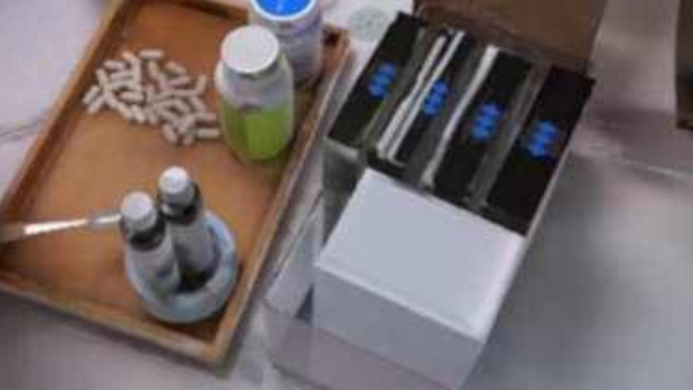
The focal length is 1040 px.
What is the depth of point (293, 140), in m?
0.78
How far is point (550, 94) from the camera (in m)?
0.60
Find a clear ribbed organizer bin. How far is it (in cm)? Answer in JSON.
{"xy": [366, 383], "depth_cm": 63.6}
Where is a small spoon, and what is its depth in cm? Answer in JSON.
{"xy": [107, 217], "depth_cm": 71.0}
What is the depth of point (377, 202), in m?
0.55
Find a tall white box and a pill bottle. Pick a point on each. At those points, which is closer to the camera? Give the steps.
Tall white box: at (412, 292), depth ~ 52.3 cm
Pill bottle: at (252, 114), depth ~ 71.1 cm
Depths: 52.3 < 71.1
Answer: tall white box
